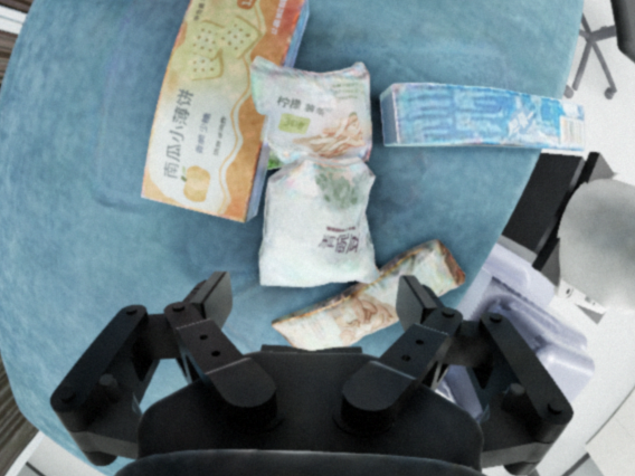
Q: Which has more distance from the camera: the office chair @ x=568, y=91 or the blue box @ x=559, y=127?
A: The farther one is the office chair.
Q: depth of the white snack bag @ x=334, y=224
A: Roughly 222 mm from the viewpoint.
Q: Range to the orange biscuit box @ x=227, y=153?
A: The orange biscuit box @ x=227, y=153 sits about 214 mm away.
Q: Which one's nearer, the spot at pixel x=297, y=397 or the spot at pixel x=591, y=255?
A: The spot at pixel x=297, y=397, I think.
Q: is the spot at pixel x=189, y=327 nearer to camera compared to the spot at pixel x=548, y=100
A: yep
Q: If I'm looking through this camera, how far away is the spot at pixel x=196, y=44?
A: Roughly 188 mm.
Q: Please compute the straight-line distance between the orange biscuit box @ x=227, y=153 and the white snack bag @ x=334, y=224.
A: Roughly 98 mm.
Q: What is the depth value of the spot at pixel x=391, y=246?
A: Maybe 283 mm.
